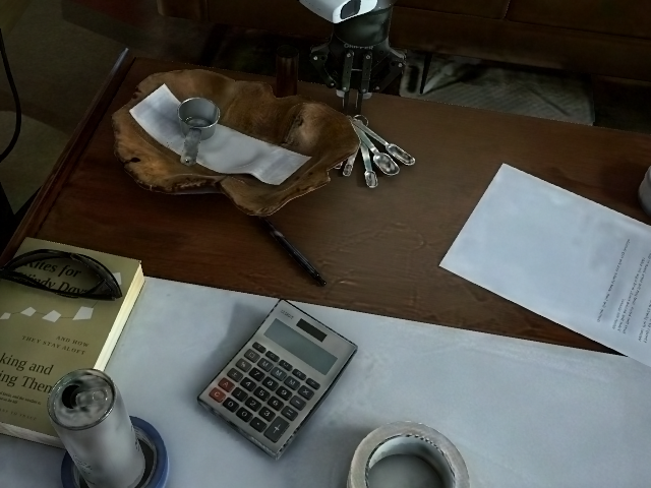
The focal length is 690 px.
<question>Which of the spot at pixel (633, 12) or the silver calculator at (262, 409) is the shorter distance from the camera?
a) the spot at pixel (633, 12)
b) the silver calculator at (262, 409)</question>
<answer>b</answer>
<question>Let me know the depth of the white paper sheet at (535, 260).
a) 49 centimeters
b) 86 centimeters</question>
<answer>b</answer>
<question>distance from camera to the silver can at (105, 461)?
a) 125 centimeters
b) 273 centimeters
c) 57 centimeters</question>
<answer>c</answer>
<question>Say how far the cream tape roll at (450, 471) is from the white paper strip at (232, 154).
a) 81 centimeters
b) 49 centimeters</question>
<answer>b</answer>
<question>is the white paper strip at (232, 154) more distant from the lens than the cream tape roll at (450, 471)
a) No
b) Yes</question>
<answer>b</answer>
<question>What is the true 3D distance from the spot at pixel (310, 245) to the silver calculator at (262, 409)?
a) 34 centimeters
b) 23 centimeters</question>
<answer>b</answer>
